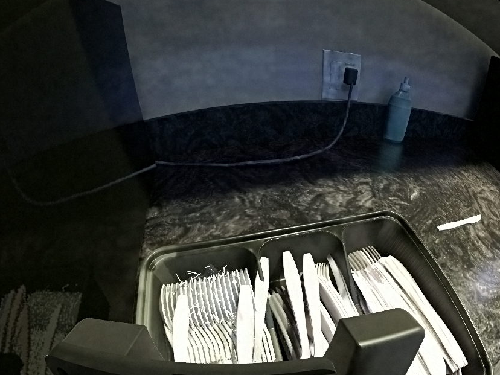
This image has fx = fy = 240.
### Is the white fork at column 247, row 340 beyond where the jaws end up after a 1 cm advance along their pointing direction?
Yes.

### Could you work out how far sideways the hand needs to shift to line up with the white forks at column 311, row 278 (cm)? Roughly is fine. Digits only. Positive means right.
6

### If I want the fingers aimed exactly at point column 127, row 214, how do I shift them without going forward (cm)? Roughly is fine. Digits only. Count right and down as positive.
[-14, -7]

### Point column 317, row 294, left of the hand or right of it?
right

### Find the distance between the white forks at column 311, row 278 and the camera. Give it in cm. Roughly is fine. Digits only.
21

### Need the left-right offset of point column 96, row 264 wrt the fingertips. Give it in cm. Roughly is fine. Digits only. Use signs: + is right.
-13

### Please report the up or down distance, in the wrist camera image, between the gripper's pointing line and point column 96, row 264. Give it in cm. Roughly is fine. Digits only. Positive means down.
-5

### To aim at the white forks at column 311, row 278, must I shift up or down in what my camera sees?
up

